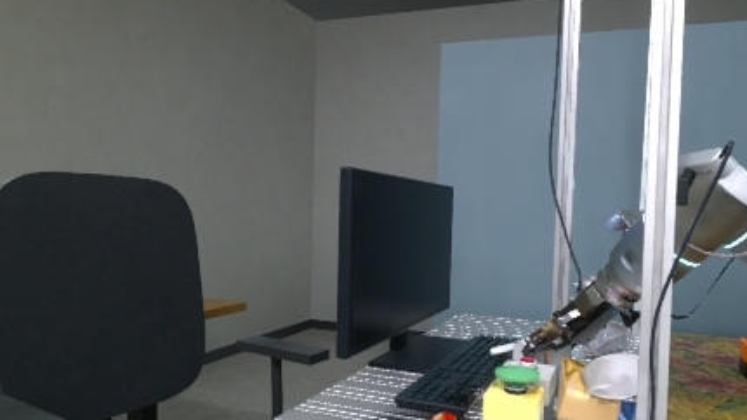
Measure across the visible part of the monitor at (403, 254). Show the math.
Physical size: about 37.9 cm
Opposite edges: (401, 369), (405, 177)
Apparent size = sqrt((405 - 401)^2 + (369 - 177)^2) = 192 px
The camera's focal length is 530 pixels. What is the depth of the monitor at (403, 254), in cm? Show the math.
Depth = focal length * physical size / apparent size = 530 * 37.9 / 192 = 104.6 cm
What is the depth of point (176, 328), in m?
1.351
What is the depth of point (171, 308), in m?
1.345
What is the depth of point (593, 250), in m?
1.494
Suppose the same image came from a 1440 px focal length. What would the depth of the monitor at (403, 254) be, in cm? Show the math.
Depth = focal length * physical size / apparent size = 1440 * 37.9 / 192 = 284.2 cm
